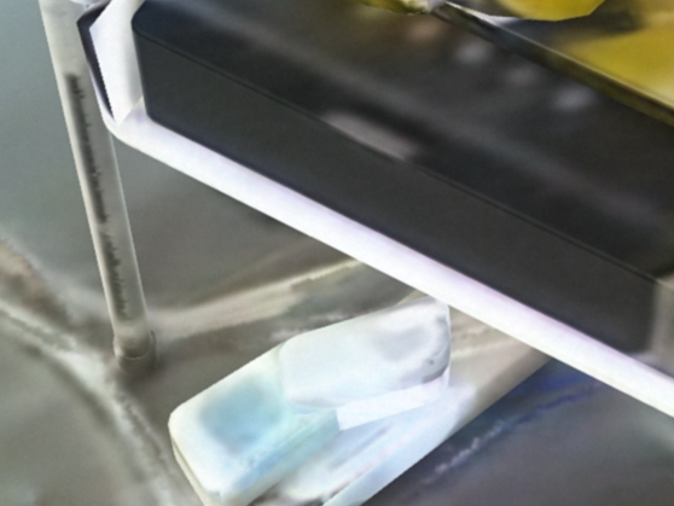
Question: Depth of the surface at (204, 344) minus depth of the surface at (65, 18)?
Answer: The distance from the camera to the surface at (204, 344) exceeds that to the surface at (65, 18) by 8.6 in.

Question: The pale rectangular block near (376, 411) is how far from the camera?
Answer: The pale rectangular block near (376, 411) lies at roughly 37.6 in from the camera.

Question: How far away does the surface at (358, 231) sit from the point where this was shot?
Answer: Along the camera's viewing axis, the surface at (358, 231) is 30.8 in out.

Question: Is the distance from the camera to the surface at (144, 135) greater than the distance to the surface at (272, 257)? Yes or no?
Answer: No.

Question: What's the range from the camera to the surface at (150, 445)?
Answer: Looking through the camera, the surface at (150, 445) is about 39.3 in away.

